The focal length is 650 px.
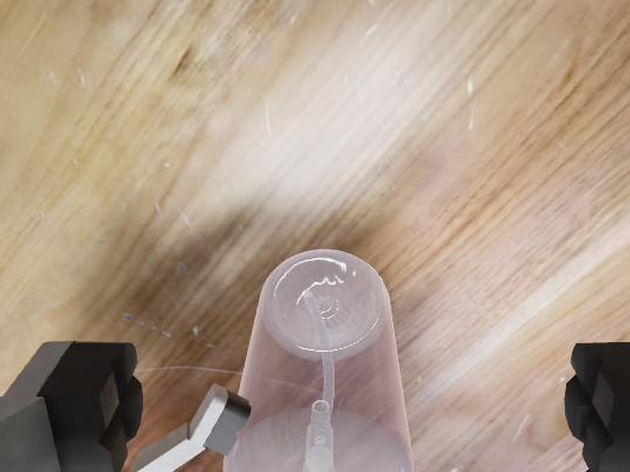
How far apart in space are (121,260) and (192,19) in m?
0.13

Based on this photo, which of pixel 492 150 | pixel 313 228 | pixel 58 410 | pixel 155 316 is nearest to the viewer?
pixel 58 410

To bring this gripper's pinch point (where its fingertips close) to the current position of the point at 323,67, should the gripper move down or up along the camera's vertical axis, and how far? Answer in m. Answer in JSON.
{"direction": "up", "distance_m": 0.103}

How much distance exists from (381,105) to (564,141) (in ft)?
0.30

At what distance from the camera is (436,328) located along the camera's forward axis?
14.07 inches

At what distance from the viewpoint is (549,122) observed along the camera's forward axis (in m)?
0.31

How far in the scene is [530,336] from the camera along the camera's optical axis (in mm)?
357

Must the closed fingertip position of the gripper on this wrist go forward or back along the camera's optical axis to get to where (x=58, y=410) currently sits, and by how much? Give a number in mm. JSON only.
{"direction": "back", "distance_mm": 18}

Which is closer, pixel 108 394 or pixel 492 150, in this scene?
pixel 108 394

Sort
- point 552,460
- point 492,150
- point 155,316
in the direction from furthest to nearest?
point 552,460
point 155,316
point 492,150

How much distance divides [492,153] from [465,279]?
70mm

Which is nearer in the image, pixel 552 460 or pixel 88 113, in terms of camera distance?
pixel 88 113

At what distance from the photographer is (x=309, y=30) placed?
11.63 inches

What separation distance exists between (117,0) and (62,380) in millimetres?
237

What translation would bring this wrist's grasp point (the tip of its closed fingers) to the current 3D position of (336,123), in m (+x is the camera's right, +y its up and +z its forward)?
(0.003, 0.079, 0.195)

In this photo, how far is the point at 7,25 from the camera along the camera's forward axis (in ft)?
0.99

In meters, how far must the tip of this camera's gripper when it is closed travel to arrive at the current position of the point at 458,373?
0.27

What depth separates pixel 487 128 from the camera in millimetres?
310

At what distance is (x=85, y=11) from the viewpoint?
0.30 m

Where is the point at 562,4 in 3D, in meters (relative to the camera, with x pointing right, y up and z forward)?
(0.111, 0.104, 0.286)

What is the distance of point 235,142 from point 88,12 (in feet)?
0.29

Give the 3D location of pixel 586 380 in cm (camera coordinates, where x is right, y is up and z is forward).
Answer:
(4.6, -2.4, 10.7)

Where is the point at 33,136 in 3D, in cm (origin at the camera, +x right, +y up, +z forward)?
(-13.8, 4.9, 32.1)

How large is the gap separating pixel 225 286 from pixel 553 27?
0.21 metres

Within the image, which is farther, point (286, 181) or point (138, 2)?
point (286, 181)

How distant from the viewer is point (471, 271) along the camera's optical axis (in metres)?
0.34

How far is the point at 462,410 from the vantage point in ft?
1.25
